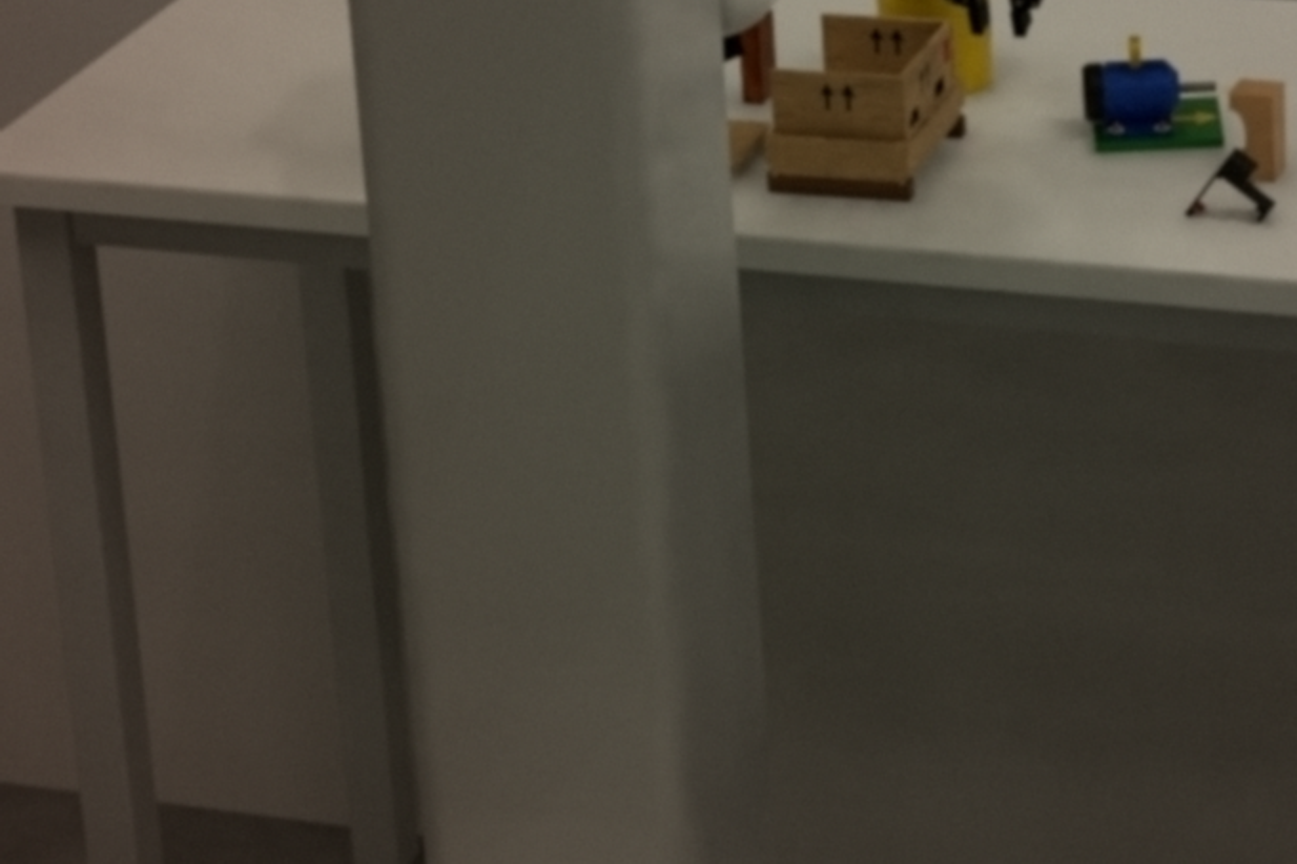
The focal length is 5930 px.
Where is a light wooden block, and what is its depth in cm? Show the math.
Location: (1267, 126)
Edge pixels: (1256, 80), (1256, 180)
Apparent span = 180 − 80 = 100 px
Actual span ≈ 6.4 cm
Distance = focal length × actual span / apparent span = 5930 × 6.4 / 100 = 379.5 cm
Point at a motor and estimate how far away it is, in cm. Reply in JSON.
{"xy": [1139, 84], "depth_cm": 385.3}
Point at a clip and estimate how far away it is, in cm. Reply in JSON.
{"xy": [1240, 172], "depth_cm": 371.0}
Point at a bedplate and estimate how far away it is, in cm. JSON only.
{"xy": [1198, 113], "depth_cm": 388.5}
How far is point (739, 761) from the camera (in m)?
3.468
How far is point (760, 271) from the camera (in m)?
3.808
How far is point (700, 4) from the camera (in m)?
3.310
